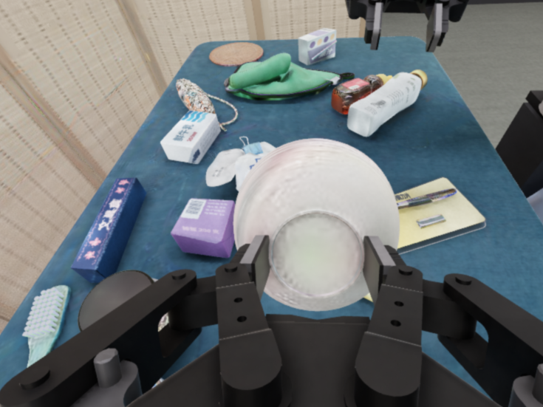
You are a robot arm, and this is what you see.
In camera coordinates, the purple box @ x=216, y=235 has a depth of 371 mm.
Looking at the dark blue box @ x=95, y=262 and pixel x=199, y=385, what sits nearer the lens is pixel x=199, y=385.
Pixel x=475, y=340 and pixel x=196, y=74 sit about 841 mm from each other.
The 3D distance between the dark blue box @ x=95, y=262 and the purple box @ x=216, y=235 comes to 152 mm.
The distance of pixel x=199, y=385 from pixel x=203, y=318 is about 48 mm.
